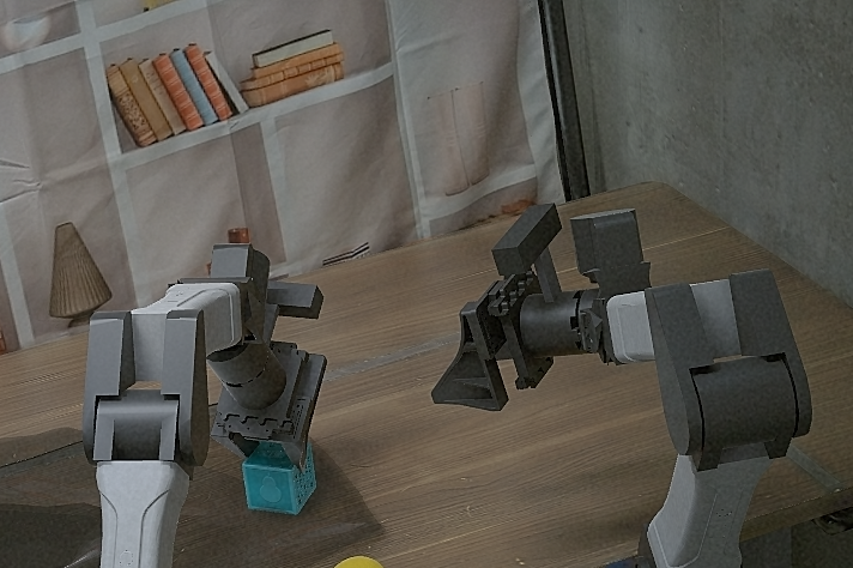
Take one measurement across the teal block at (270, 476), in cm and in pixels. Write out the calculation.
Actual size ≈ 7.6 cm
Endpoints: (243, 476), (315, 478)
Size in pixels = √((315 - 243)² + (478 - 476)²) = 72 px
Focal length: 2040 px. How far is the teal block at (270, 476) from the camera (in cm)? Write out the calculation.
Depth = focal length · actual size / size in pixels = 2040 · 7.6 / 72 = 215.3 cm
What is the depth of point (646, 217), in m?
2.557
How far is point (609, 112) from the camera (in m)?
2.760
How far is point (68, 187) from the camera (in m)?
2.386
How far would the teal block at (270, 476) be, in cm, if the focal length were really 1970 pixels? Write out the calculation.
Depth = focal length · actual size / size in pixels = 1970 · 7.6 / 72 = 207.9 cm
